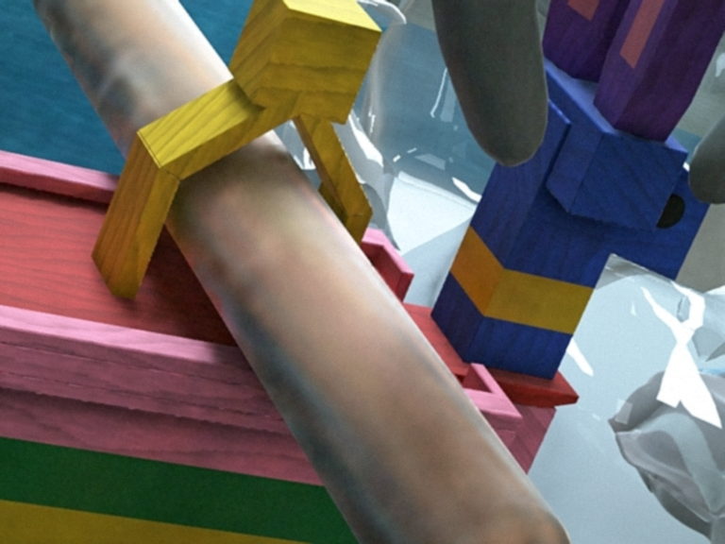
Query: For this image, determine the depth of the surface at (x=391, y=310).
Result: 17.1 inches.
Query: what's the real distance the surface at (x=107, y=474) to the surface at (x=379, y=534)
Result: 3.5 inches.
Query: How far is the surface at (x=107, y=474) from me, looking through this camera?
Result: 18.3 inches.
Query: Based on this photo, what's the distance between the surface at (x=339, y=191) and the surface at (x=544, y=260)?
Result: 1.9 inches.
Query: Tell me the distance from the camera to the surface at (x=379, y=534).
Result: 15.4 inches.
